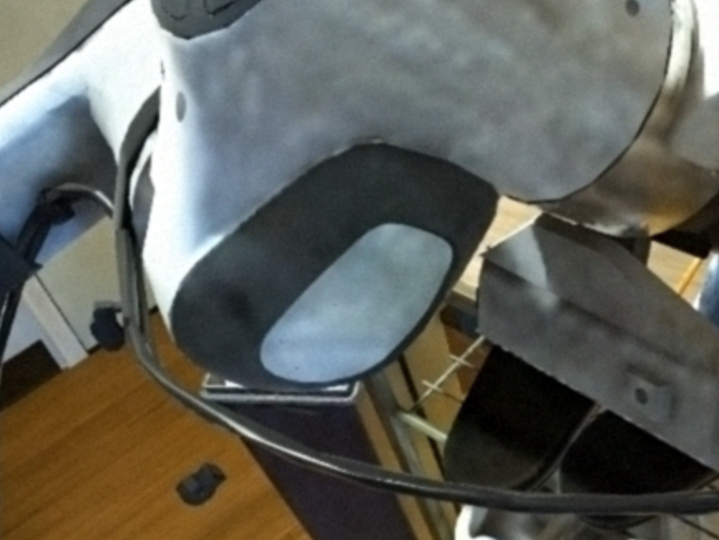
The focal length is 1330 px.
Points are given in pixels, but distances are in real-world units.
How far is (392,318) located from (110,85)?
0.134 meters

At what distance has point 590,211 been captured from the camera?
42.2 centimetres

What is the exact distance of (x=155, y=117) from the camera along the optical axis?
42.0cm

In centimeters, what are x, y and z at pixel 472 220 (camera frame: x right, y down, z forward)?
(3.3, -1.5, 38.9)

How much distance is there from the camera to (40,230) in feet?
1.624

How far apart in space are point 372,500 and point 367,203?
91.1 centimetres

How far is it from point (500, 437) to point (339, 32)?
627 millimetres

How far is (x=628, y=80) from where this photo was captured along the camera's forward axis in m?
0.387

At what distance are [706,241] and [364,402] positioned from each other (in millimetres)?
708

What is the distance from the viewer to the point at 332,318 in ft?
1.298

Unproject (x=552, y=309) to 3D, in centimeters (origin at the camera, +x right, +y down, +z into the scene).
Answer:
(6.8, 1.4, 46.6)

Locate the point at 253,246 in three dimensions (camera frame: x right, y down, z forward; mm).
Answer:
(-30, -7, 381)

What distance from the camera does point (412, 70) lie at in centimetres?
35.3

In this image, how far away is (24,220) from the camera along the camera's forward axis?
19.46 inches

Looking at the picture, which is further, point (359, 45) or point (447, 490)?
point (359, 45)

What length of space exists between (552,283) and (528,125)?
97mm

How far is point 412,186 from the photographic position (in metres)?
0.374

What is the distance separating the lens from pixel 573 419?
36.03 inches

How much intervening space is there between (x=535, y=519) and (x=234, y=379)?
28.05 inches
